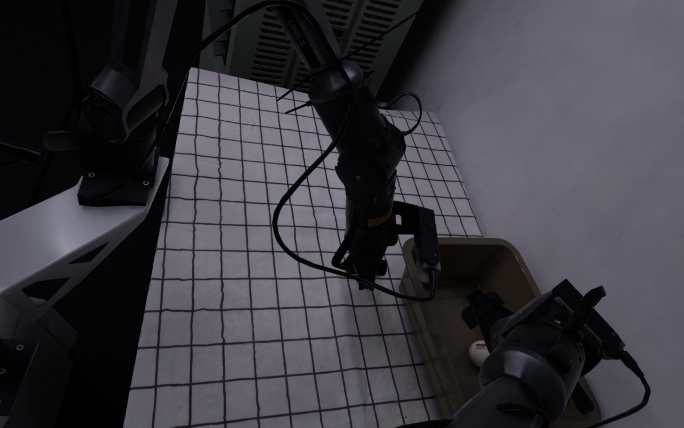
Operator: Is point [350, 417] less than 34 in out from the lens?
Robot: yep
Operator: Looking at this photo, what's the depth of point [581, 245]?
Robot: 25.6 in
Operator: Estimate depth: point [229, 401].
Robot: 20.1 in
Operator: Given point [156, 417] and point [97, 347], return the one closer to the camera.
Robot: point [156, 417]
